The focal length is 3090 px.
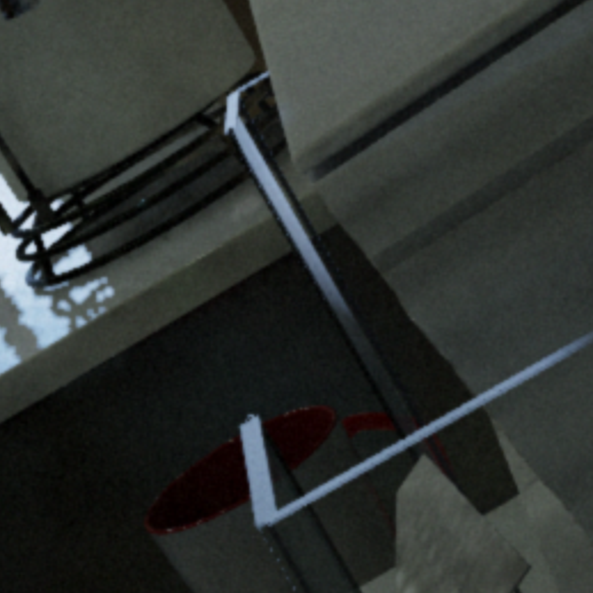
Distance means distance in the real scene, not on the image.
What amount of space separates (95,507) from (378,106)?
1047 millimetres

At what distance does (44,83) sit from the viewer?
147.0 cm

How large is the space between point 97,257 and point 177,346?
0.499 feet

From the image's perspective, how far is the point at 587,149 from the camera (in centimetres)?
35.4

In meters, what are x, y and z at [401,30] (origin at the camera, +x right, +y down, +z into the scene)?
(0.013, -0.033, 0.387)

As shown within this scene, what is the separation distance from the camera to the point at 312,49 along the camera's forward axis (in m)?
0.42

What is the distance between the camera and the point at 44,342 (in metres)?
1.39

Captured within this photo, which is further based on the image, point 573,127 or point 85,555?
point 85,555

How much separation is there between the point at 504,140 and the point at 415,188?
1.2 centimetres

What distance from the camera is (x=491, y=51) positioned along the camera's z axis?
360 mm

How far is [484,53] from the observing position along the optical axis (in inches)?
13.90

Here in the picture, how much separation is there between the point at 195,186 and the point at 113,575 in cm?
23.8

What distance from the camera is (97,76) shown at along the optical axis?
146.7 cm

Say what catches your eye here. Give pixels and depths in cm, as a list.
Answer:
- dark wire holder (40,209): 148.2 cm

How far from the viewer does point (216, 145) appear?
1618 mm

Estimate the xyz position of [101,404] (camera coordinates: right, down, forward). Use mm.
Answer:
(-87, 48, 1381)
